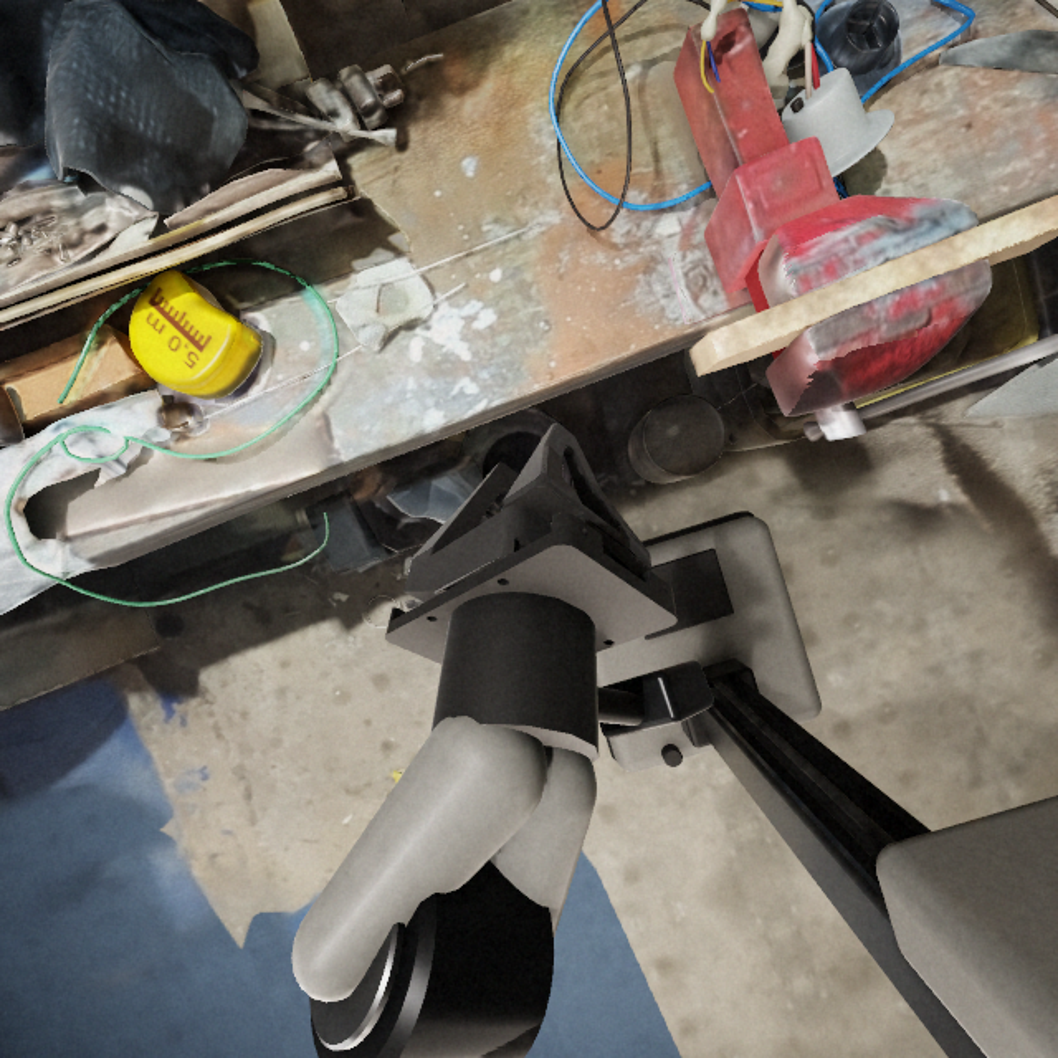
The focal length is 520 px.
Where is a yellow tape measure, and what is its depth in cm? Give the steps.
Location: (179, 324)
Edges: (157, 381), (219, 304)
Apparent size = sqrt((219 - 157)**2 + (381 - 304)**2) = 99 px
Physical size ~ 7.0 cm
Depth = focal length * physical size / apparent size = 520 * 7.0 / 99 = 36.8 cm
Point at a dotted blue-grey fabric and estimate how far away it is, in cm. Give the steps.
Location: (157, 118)
Edges: (114, 193), (164, 41)
Apparent size = sqrt((164 - 114)**2 + (193 - 41)**2) = 160 px
Physical size ~ 9.1 cm
Depth = focal length * physical size / apparent size = 520 * 9.1 / 160 = 29.6 cm
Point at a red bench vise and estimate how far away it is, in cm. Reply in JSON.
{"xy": [807, 243], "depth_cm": 27.4}
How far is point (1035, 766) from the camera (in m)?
1.314
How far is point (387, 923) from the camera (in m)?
0.134
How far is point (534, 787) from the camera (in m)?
0.151
